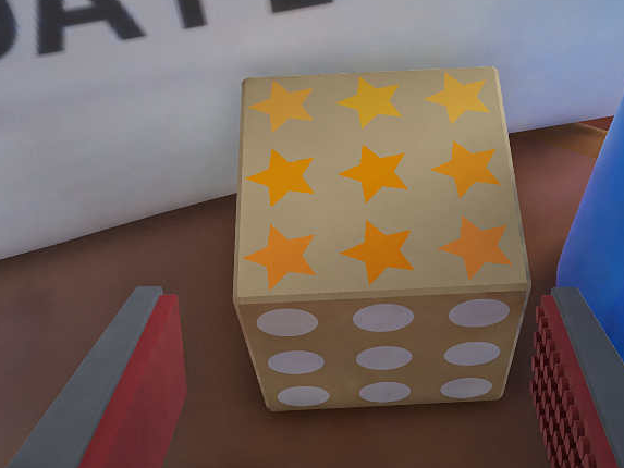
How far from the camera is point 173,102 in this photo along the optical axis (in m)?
0.204

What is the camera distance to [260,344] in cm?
18.5

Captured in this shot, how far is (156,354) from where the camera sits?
0.152m

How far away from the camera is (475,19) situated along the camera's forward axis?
0.663 feet

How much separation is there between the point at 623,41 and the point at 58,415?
0.159 m

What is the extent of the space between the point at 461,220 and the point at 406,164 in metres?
0.017

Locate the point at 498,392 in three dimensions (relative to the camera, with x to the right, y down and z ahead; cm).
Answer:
(4.3, 3.7, 20.9)

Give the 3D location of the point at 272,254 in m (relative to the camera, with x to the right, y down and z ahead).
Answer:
(-0.007, 0.004, 0.174)

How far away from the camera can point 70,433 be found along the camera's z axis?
0.128 metres

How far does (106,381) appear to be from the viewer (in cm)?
14.0

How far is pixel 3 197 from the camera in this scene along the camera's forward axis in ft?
0.712

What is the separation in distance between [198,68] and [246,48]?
0.011 meters

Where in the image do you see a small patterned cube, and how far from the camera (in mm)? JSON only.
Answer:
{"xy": [419, 213], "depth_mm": 177}

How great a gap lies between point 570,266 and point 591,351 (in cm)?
6.3

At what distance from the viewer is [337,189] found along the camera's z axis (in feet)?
0.595
